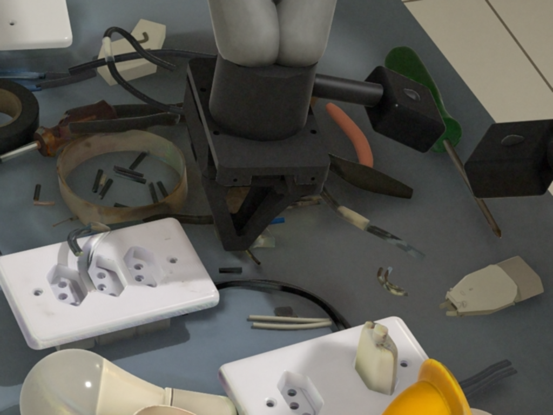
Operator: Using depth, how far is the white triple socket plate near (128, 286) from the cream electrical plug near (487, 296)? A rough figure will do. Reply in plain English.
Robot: approx 0.2 meters
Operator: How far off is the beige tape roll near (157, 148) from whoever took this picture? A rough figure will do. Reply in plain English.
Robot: The beige tape roll near (157, 148) sits about 1.4 meters away.
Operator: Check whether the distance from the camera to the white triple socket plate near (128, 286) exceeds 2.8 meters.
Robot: nope
